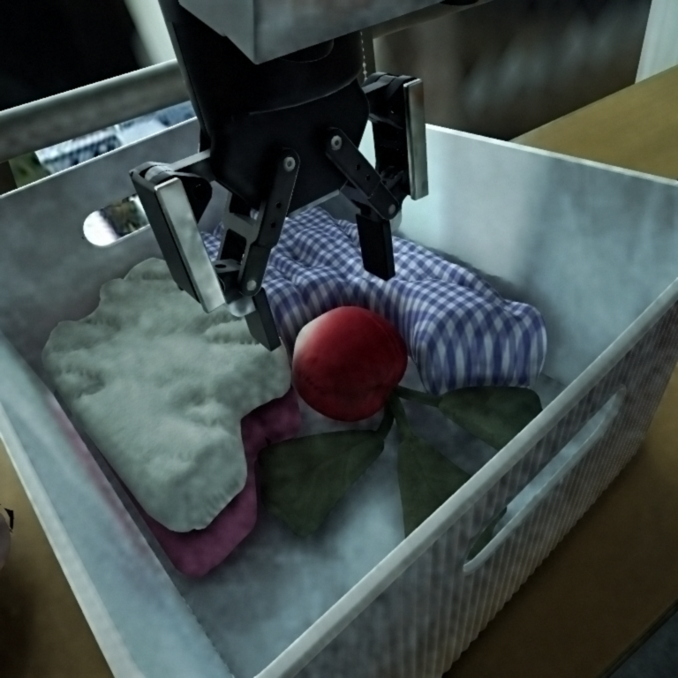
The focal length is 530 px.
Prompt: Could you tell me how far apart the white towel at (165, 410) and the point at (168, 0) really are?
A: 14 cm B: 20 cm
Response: B: 20 cm

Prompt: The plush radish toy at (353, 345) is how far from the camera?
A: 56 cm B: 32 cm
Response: B: 32 cm

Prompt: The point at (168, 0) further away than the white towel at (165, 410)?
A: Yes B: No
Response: B: No

